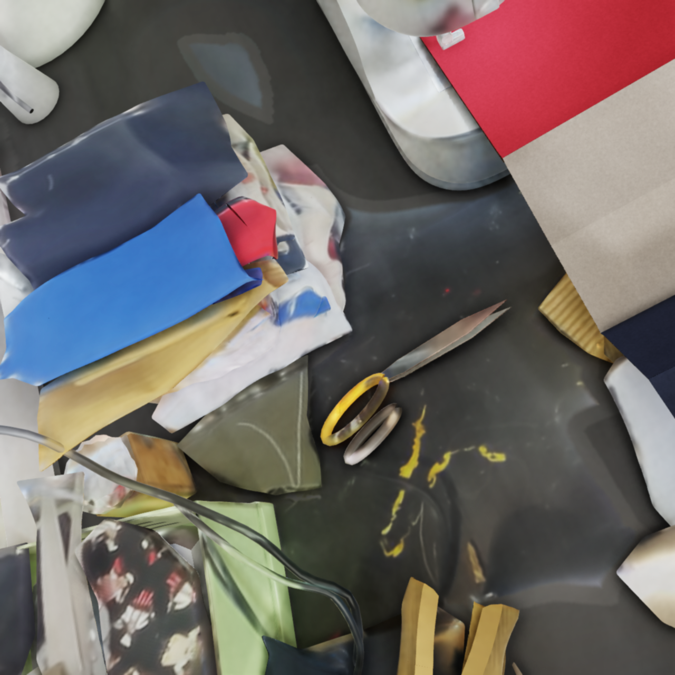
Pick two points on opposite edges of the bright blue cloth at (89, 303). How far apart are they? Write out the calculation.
Real span ≈ 17.4 cm
Opposite edges: (5, 343), (228, 239)
Apparent span = √((228 − 5)² + (343 − 239)²) = 246 px
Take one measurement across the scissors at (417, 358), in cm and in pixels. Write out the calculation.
Real span ≈ 15.4 cm
Opposite edges: (320, 436), (474, 313)
Apparent span = √((474 − 320)² + (436 − 313)²) = 197 px
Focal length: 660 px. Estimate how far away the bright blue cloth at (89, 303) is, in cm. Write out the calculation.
Distance = focal length × real span / apparent span = 660 × 17.4 / 246 = 46.7 cm
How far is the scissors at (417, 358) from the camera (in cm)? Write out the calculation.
Distance = focal length × real span / apparent span = 660 × 15.4 / 197 = 51.6 cm
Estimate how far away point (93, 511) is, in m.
0.483
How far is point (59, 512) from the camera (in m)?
0.454
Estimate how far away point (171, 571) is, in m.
0.428
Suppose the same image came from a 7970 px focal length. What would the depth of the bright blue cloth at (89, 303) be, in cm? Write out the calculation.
Distance = focal length × real span / apparent span = 7970 × 17.4 / 246 = 563.7 cm
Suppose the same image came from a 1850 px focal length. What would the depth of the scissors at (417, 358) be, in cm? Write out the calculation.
Distance = focal length × real span / apparent span = 1850 × 15.4 / 197 = 144.6 cm
